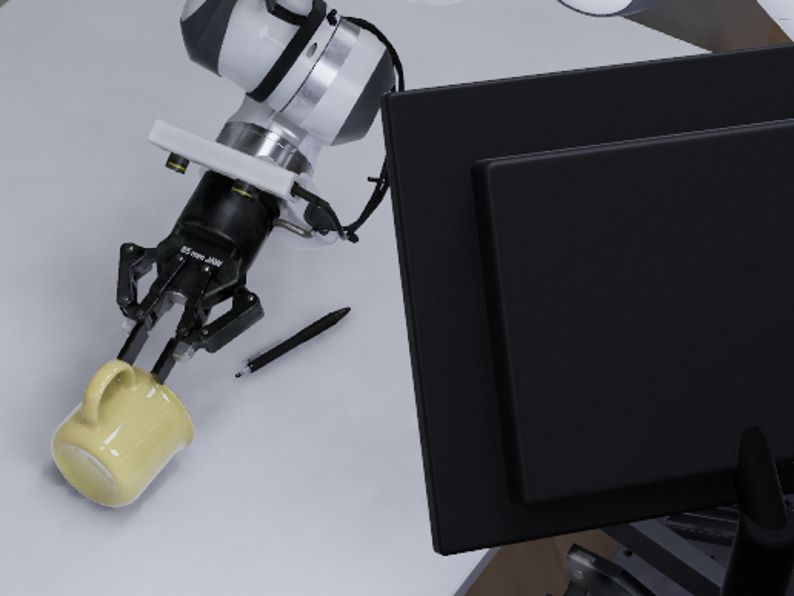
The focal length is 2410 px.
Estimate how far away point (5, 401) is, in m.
2.12
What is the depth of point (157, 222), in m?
2.31
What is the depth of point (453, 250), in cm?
123.3
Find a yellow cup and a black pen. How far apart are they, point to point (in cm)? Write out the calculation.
Yellow cup: pixel (117, 441), depth: about 197.9 cm
Black pen: pixel (305, 334), depth: about 218.9 cm
Offset in the image plane: about 17.6 cm
Depth offset = 218.9 - 197.9 = 21.0 cm
Distance = sqrt(offset in the image plane^2 + depth offset^2) = sqrt(17.6^2 + 21.0^2) = 27.4 cm
